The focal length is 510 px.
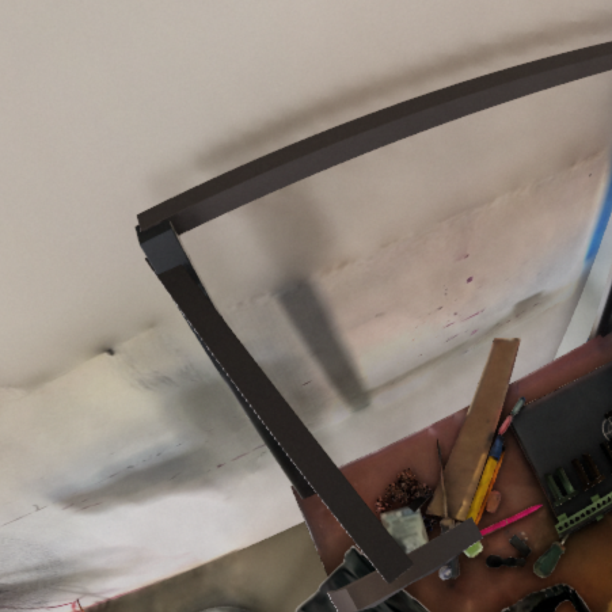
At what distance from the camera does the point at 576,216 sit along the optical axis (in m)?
0.840

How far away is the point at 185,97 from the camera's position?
40.7 centimetres

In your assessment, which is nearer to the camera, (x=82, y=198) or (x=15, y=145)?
(x=15, y=145)

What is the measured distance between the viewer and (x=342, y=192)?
1.874 ft

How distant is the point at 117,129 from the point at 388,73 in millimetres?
270

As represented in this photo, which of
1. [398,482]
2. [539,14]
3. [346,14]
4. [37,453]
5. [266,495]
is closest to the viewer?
[346,14]

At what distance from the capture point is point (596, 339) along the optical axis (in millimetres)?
902

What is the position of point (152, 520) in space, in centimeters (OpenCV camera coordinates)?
(-34.7, 48.7, 104.3)

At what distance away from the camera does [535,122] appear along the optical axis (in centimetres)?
61.3

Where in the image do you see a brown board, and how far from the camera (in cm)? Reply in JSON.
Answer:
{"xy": [481, 434], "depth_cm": 83.8}

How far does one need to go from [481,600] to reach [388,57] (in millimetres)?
776

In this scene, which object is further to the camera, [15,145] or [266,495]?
[266,495]

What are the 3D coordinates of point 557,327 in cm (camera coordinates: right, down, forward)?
(65.6, 4.8, 121.2)

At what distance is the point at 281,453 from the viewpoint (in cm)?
70.4

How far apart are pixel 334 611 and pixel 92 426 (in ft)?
1.515

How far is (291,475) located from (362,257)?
14.01 inches

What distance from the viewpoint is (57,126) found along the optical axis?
37.2cm

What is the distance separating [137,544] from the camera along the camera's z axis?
1129 mm
